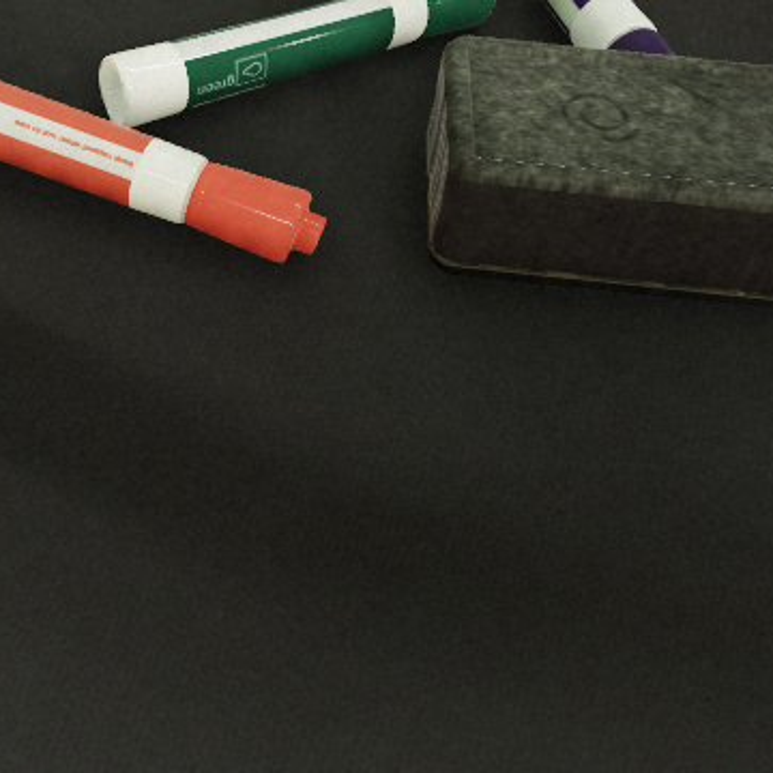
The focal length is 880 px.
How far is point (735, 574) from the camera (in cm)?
16.7
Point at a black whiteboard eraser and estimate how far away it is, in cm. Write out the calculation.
Location: (763, 149)
Edge pixels: (677, 298), (701, 58)
Size in pixels = √((701 − 677)² + (298 − 58)²) = 241 px
Physical size ≈ 5.6 cm
Distance = focal length × physical size ÷ size in pixels = 880 × 5.6 ÷ 241 = 20.4 cm
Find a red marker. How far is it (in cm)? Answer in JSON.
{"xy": [142, 170], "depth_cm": 19.0}
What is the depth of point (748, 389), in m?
0.19
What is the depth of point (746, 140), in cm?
18.9
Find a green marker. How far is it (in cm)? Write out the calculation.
Location: (239, 52)
Edge pixels: (256, 21), (274, 83)
Size in pixels = √((274 − 256)² + (83 − 21)²) = 65 px
Physical size ≈ 1.5 cm
Distance = focal length × physical size ÷ size in pixels = 880 × 1.5 ÷ 65 = 20.3 cm
